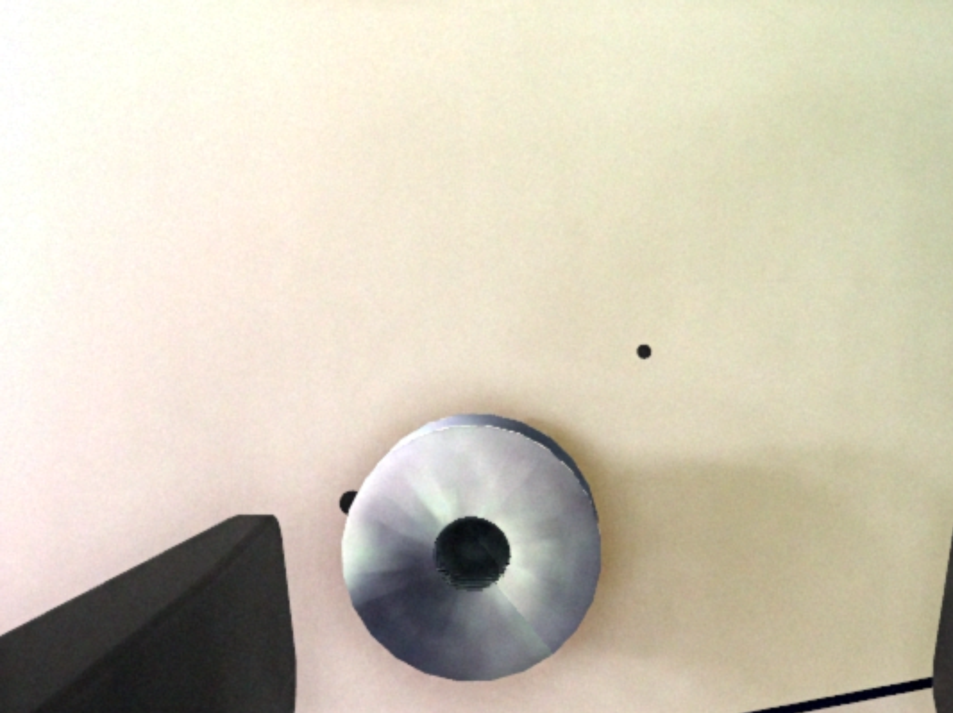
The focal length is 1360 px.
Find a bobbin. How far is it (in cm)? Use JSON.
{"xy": [480, 540], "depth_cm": 11.2}
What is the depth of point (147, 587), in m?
0.067
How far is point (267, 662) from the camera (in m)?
0.083
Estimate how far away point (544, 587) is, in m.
0.106
